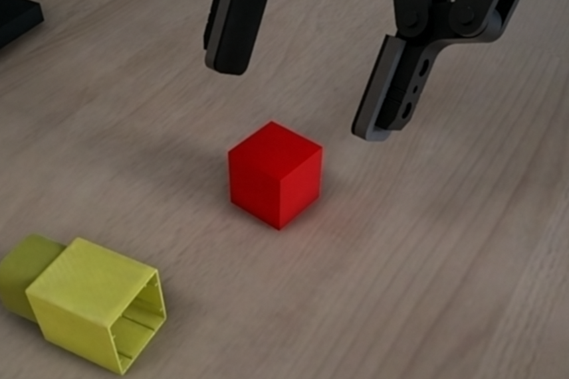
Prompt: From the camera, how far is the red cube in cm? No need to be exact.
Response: 29 centimeters

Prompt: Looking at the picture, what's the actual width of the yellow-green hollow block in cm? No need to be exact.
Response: 4 centimeters

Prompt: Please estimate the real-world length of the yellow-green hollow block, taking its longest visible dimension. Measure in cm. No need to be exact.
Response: 6 centimeters

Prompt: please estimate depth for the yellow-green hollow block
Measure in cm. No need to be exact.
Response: 24 centimeters

